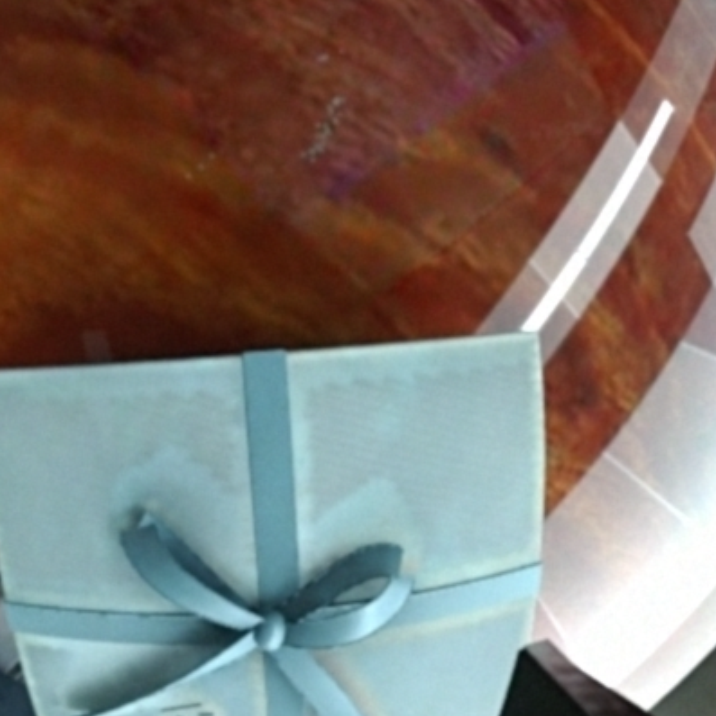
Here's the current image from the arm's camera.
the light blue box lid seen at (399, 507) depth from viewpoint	11.7 cm
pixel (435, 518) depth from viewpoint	11.9 cm
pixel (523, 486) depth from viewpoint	12.5 cm
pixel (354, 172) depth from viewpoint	15.6 cm
